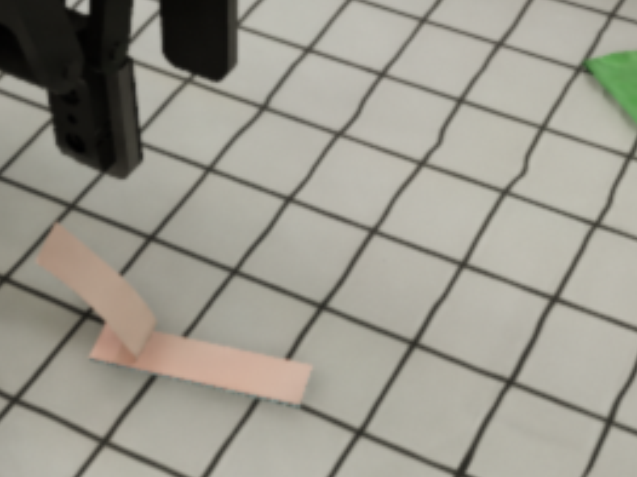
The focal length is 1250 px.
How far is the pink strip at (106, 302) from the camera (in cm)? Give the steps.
Physical size ≈ 5.3 cm
Edge pixels: (51, 231), (142, 348)
Size in pixels = √((142 − 51)² + (348 − 231)²) = 148 px
Depth = focal length × physical size ÷ size in pixels = 1250 × 5.3 ÷ 148 = 44.8 cm
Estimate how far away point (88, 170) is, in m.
0.520
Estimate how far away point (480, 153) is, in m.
0.529
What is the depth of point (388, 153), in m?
0.529
